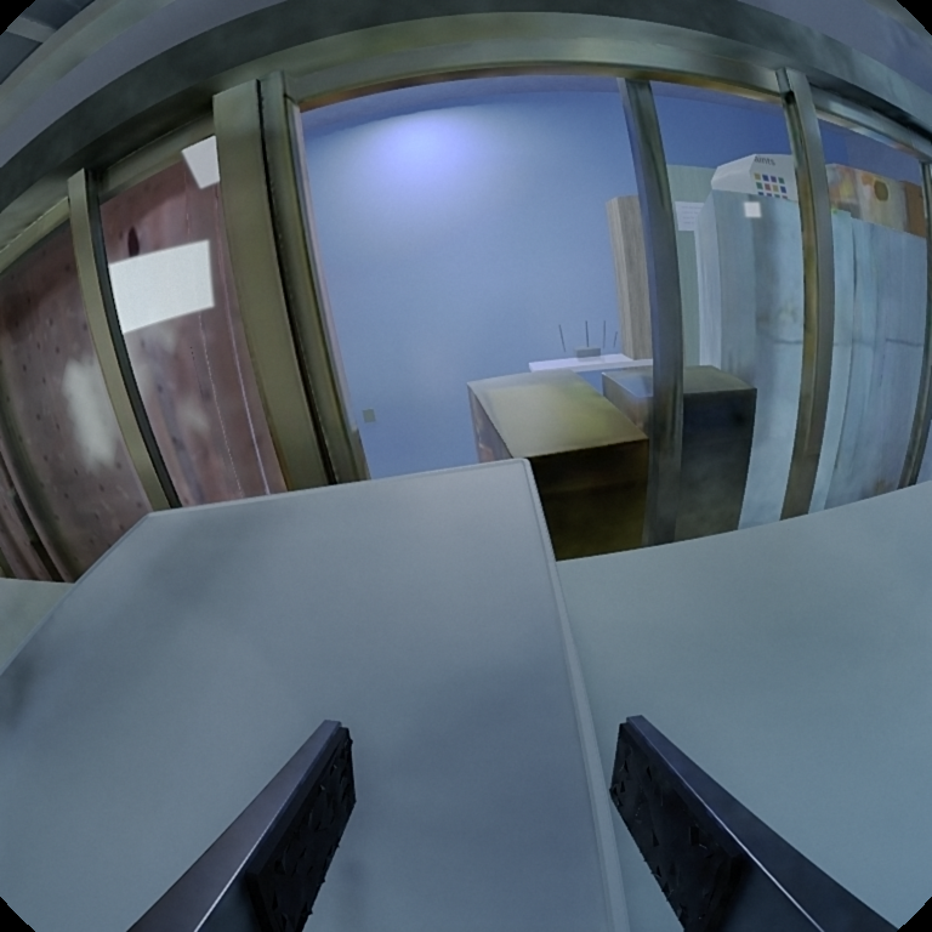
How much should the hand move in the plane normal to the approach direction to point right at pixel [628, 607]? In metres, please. 0.078 metres to the right / 0.013 metres up
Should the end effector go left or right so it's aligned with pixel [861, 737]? right
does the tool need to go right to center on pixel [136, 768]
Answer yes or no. no
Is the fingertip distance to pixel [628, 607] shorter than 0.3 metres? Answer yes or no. yes
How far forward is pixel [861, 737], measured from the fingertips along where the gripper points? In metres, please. about 0.021 metres
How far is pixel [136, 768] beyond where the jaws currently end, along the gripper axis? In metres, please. about 0.013 metres
